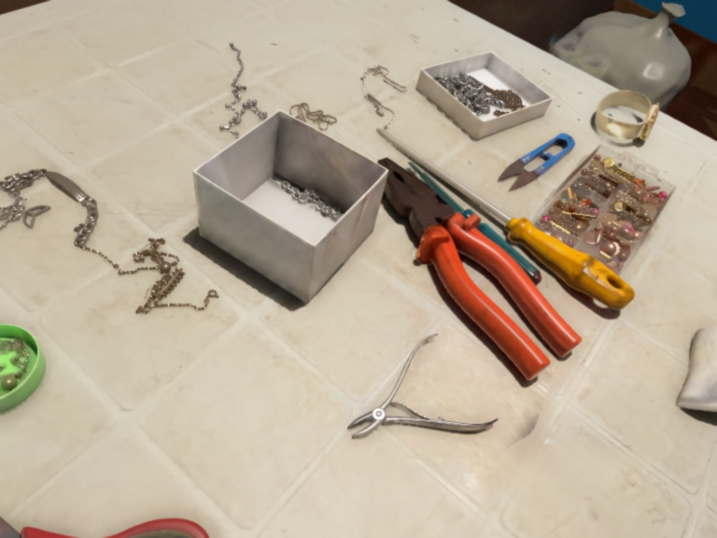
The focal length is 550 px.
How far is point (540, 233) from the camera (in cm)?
42.2
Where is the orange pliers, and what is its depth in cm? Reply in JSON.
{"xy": [406, 193], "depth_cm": 42.1}
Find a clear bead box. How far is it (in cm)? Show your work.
Location: (596, 240)
Opposite edges: (564, 180), (650, 229)
Span in pixels = √((650 - 564)² + (229 - 180)²) = 99 px
Real span ≈ 8.0 cm
Depth = focal length · real span / span in pixels = 550 · 8.0 / 99 = 44.4 cm
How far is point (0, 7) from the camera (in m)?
0.512
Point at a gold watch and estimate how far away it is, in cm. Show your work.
Location: (625, 97)
Opposite edges: (597, 105), (653, 124)
Span in pixels = √((653 - 597)² + (124 - 105)²) = 59 px
Real span ≈ 5.8 cm
Depth = focal length · real span / span in pixels = 550 · 5.8 / 59 = 54.1 cm
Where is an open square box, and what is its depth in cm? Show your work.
Location: (290, 258)
Opposite edges: (216, 153), (361, 245)
Span in pixels = √((361 - 216)² + (245 - 153)²) = 172 px
Real span ≈ 11.5 cm
Depth = focal length · real span / span in pixels = 550 · 11.5 / 172 = 36.8 cm
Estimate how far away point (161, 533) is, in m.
0.263
